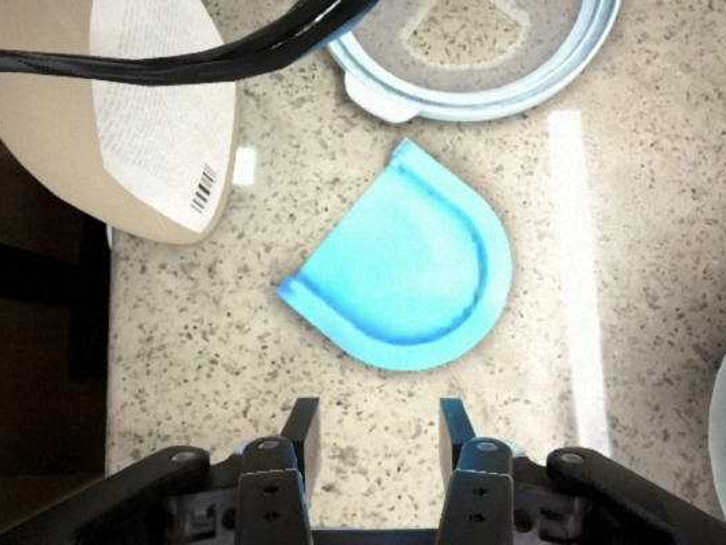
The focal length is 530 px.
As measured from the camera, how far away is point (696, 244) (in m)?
0.29

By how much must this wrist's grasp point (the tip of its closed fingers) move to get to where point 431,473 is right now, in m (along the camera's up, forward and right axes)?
(-0.058, 0.111, 0.031)

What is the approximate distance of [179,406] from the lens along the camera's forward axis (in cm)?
29.8

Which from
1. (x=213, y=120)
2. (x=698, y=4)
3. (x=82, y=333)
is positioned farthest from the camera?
(x=82, y=333)

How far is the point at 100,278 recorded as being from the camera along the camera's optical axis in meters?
1.06

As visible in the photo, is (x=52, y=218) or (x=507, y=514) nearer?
(x=507, y=514)

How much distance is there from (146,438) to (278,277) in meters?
0.11

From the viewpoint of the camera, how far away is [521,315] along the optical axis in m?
0.29

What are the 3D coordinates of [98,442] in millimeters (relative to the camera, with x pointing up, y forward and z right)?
(-361, 1156, -562)

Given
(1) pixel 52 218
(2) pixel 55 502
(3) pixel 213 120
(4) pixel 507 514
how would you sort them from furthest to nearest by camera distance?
(1) pixel 52 218 → (2) pixel 55 502 → (3) pixel 213 120 → (4) pixel 507 514

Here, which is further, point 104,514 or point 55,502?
point 55,502

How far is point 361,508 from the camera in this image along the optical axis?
28.3 centimetres

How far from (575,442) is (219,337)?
203mm

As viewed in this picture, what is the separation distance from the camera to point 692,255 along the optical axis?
292 millimetres

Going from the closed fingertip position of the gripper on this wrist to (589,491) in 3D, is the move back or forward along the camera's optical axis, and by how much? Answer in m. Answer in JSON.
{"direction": "back", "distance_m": 0.065}

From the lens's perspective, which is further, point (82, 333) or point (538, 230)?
point (82, 333)

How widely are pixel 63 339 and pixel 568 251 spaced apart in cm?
119.5

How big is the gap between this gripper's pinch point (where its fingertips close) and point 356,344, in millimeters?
111

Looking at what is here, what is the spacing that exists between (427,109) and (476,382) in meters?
0.15

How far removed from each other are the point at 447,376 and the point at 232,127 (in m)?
0.18

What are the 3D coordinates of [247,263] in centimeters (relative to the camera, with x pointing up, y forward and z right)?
(0.5, 30.7, -6.6)

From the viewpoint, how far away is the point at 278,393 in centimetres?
29.5

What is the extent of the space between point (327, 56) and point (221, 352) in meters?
0.19

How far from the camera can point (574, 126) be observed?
12.08 inches

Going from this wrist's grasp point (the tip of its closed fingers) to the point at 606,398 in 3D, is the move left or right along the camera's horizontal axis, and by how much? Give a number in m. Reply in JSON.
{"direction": "right", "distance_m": 0.127}

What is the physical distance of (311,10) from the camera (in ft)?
0.36

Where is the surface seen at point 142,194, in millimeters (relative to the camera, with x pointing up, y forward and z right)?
(32, 223, -91)
